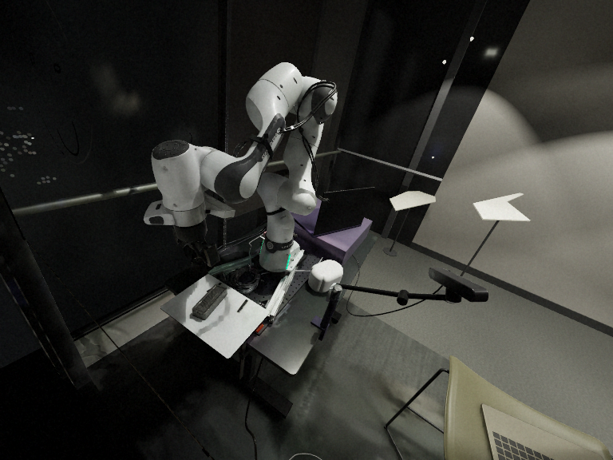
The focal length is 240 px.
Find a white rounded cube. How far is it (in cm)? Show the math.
Pixel: (332, 275)
Edges: (309, 285), (340, 265)
Apparent span = sqrt((340 - 309)**2 + (285 - 265)**2) = 37 px
True span ~ 16.4 cm
Distance = focal length * true span / apparent span = 240 * 16.4 / 37 = 106.4 cm
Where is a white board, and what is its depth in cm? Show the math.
Pixel: (223, 332)
Edges: (196, 335), (231, 288)
Apparent span = sqrt((231 - 196)**2 + (335 - 288)**2) = 59 px
True span ~ 20.0 cm
Distance = focal length * true span / apparent span = 240 * 20.0 / 59 = 81.4 cm
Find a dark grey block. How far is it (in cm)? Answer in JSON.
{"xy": [215, 297], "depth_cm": 81.4}
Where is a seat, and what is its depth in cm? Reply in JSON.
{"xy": [458, 427], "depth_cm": 69.8}
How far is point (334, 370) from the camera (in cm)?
152.6
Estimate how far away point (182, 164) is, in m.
0.477
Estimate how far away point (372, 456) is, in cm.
118.6
